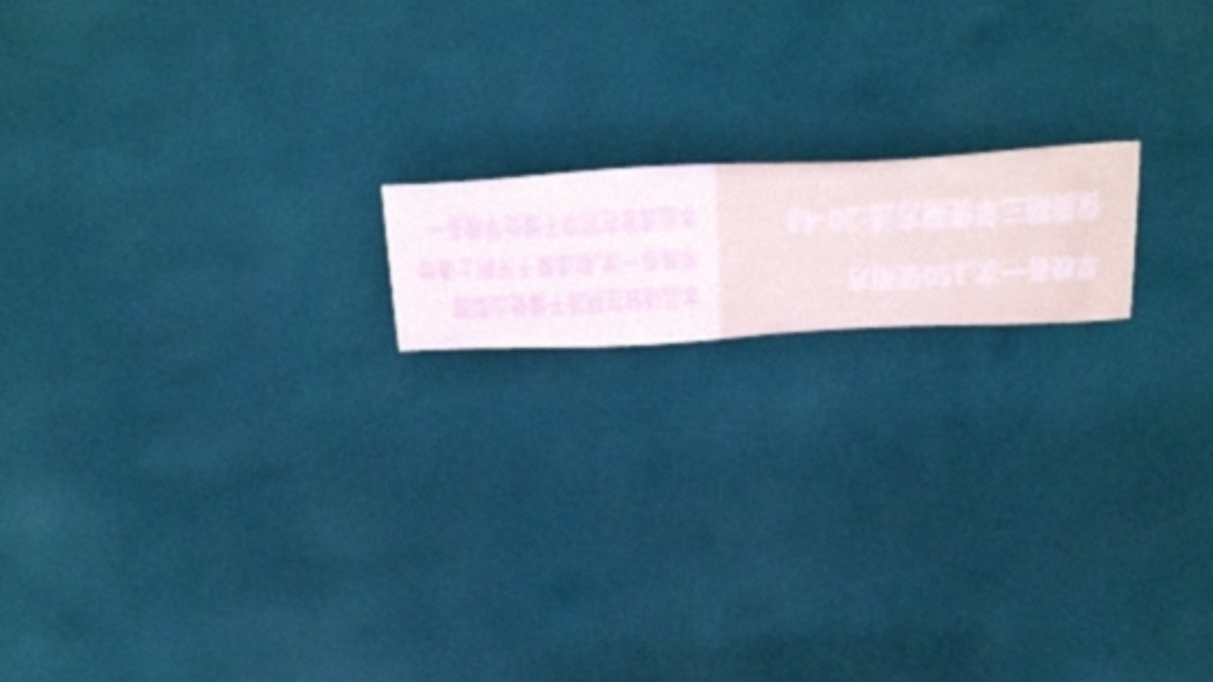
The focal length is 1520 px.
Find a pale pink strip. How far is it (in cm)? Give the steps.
Location: (476, 234)
Edge pixels: (390, 269), (1136, 230)
Span in the image = √((1136 − 390)² + (269 − 230)²) = 747 px
True span ≈ 7.6 cm
Distance from the camera = focal length × true span / span in the image = 1520 × 7.6 / 747 = 15.5 cm
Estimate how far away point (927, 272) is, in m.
0.15
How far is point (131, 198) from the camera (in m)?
0.16
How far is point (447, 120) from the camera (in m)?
0.15
